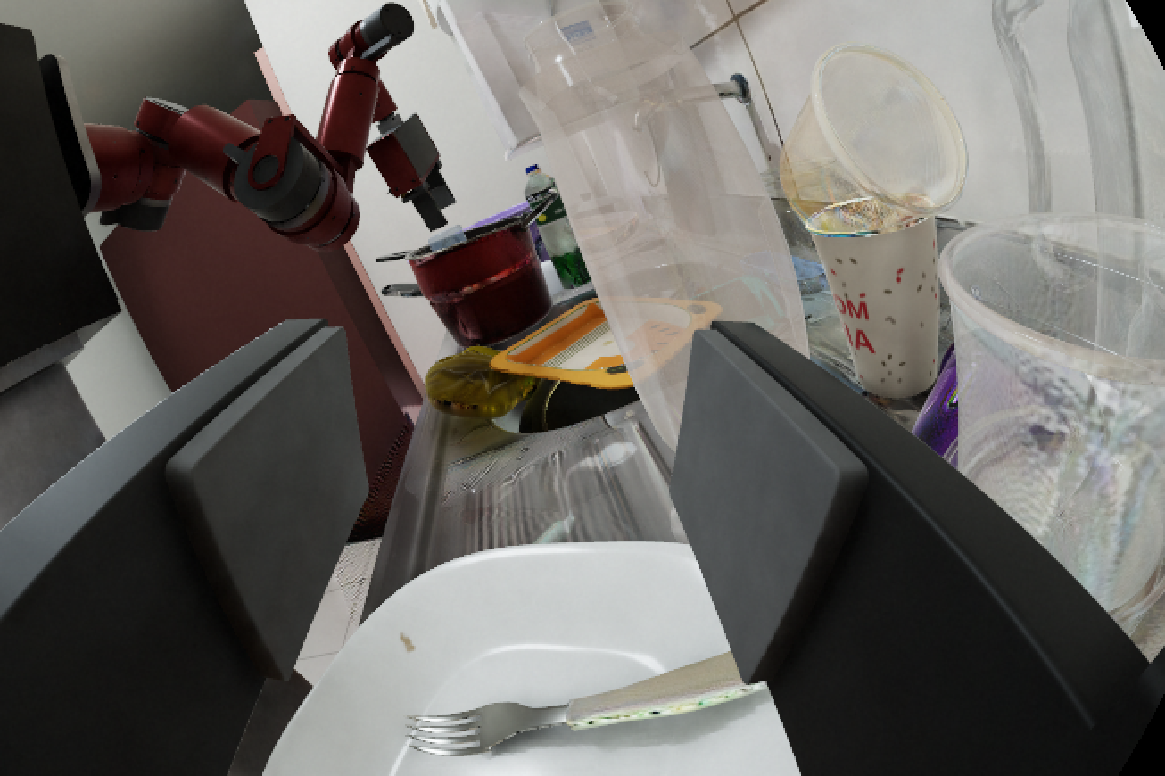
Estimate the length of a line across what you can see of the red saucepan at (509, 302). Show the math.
True span ≈ 16.1 cm
Edge pixels: (447, 330), (547, 286)
Apparent span = √((547 − 447)² + (330 − 286)²) = 109 px
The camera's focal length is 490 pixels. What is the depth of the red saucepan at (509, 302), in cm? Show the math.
Distance = focal length × true span ÷ apparent span = 490 × 16.1 ÷ 109 = 72.4 cm
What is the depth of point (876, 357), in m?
0.24
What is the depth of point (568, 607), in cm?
21.9
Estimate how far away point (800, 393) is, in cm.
4.1
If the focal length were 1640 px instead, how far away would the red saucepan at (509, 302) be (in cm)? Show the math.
Distance = focal length × true span ÷ apparent span = 1640 × 16.1 ÷ 109 = 242.2 cm
